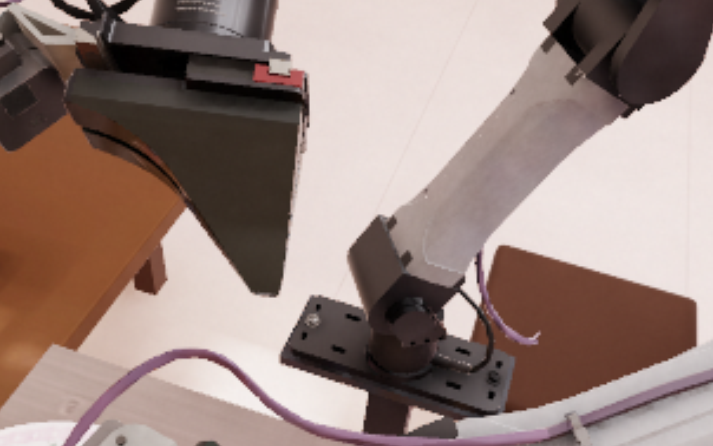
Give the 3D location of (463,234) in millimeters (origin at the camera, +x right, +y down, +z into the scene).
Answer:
(81, 9, 561)

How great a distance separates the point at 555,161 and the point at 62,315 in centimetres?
61.7

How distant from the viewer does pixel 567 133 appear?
0.513 m

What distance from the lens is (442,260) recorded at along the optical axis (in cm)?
56.9

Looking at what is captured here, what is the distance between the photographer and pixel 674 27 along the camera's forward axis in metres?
0.448

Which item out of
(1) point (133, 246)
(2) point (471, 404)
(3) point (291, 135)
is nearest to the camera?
(3) point (291, 135)

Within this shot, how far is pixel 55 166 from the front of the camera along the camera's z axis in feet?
3.516

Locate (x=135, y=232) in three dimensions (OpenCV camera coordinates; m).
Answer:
(-0.283, 0.013, 0.993)

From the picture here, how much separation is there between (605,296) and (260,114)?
96.9cm

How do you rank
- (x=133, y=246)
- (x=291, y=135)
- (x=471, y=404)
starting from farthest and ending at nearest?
(x=133, y=246) → (x=471, y=404) → (x=291, y=135)

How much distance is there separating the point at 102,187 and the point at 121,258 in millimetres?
138

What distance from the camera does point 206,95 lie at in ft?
1.077

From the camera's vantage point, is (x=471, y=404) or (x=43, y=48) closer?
(x=43, y=48)

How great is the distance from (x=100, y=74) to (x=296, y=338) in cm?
40.9

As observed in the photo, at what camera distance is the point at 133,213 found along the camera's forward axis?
3.338ft

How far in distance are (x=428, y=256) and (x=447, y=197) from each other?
47 mm

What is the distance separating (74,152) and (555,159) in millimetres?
783

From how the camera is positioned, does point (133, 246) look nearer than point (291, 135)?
No

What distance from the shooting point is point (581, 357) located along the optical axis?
3.561 feet

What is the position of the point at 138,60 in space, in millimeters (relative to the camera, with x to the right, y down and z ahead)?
(-98, -74, 349)

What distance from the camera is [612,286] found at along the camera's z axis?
1192 mm

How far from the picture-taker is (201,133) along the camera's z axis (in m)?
0.326
